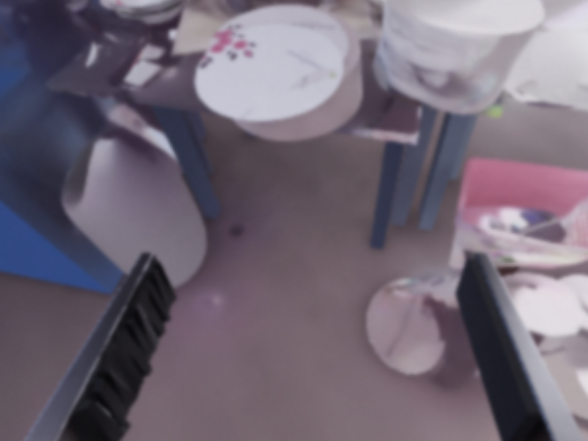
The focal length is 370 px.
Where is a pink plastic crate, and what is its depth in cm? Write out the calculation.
Location: (518, 228)
Endpoints: (533, 164), (533, 266)
Size in the image = 266 - 164 = 102 px
Real size ≈ 24.2 cm
Depth = focal length × real size / size in the image = 370 × 24.2 / 102 = 87.8 cm
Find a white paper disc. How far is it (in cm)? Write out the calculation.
Location: (275, 59)
Endpoints: (196, 72), (343, 72)
Size in the image = 343 - 196 = 147 px
Real size ≈ 19.5 cm
Depth = focal length × real size / size in the image = 370 × 19.5 / 147 = 49.1 cm
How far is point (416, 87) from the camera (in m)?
0.549
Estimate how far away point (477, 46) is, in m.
0.474
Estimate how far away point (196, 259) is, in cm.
98.4
